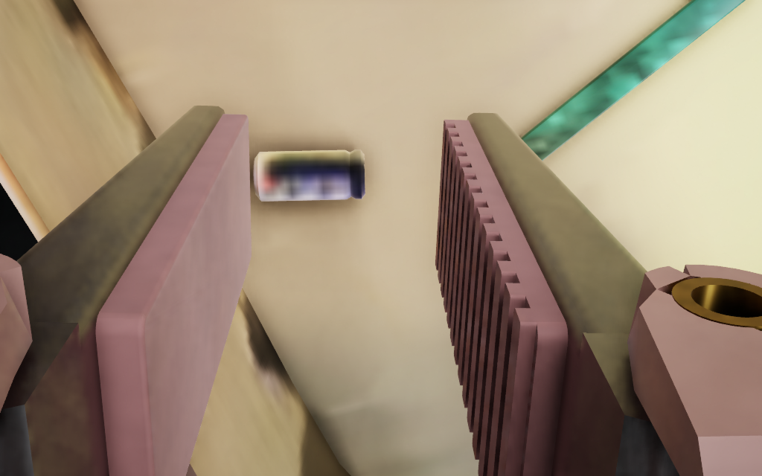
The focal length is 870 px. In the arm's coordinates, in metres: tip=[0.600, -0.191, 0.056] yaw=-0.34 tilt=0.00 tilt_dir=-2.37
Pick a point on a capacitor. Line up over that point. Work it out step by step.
Capacitor: pixel (349, 167)
Going straight down, the gripper lands at: (348, 115)
Offset right in the picture ≈ 0.000 m
Offset up in the picture ≈ -0.007 m
Picture right, in the arm's axes = (cos(yaw), sin(yaw)) = (cos(-0.34), sin(-0.34)) = (0.943, -0.333)
Picture up, in the arm's axes = (-sin(yaw), cos(yaw)) = (0.333, 0.943)
Move = offset right × picture right + offset up × picture up = 0.000 × (0.943, -0.333) + (-0.007) × (0.333, 0.943) = (-0.002, -0.007) m
Target = tip + move = (0.600, -0.191) + (-0.002, -0.007) = (0.598, -0.198) m
Length of the move = √((-0.002)² + (-0.007)²) = 0.007 m
Already lined up (within 0.02 m)? 0.007 < 0.02, so yes
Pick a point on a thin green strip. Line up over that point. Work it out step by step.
Thin green strip: pixel (690, 17)
Going straight down, the gripper lands at: (348, 115)
Offset right in the picture ≈ 0.055 m
Offset up in the picture ≈ 0.017 m
Picture right, in the arm's axes = (cos(yaw), sin(yaw)) = (cos(-0.34), sin(-0.34)) = (0.943, -0.333)
Picture up, in the arm's axes = (-sin(yaw), cos(yaw)) = (0.333, 0.943)
Move = offset right × picture right + offset up × picture up = 0.055 × (0.943, -0.333) + 0.017 × (0.333, 0.943) = (0.058, -0.002) m
Target = tip + move = (0.600, -0.191) + (0.058, -0.002) = (0.658, -0.193) m
Length of the move = √(0.058² + (-0.002)²) = 0.058 m
Already lined up (within 0.02 m)? 0.058 ≥ 0.02, so no
